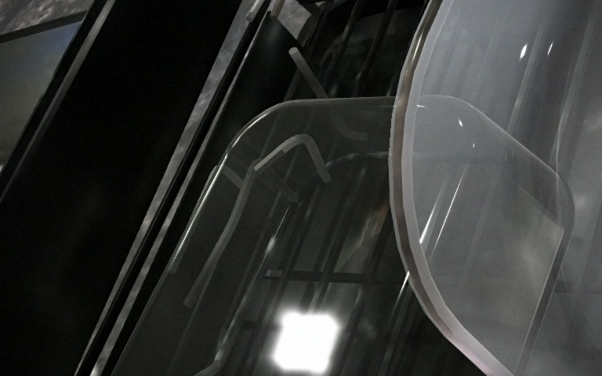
farther of point (223, 70) and point (23, 281)	Point (223, 70).
point (9, 163) z-depth	442 mm.
front-most of point (136, 10), point (404, 9)	Point (136, 10).
point (243, 103) z-depth	547 mm.
direct distance point (9, 163)–point (404, 9)	253 mm.
